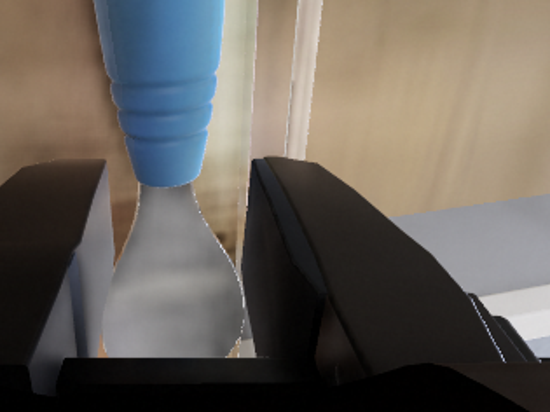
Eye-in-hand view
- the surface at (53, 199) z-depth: 2.4 in
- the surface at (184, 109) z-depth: 3.2 in
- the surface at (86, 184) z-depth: 2.6 in
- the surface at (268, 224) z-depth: 2.6 in
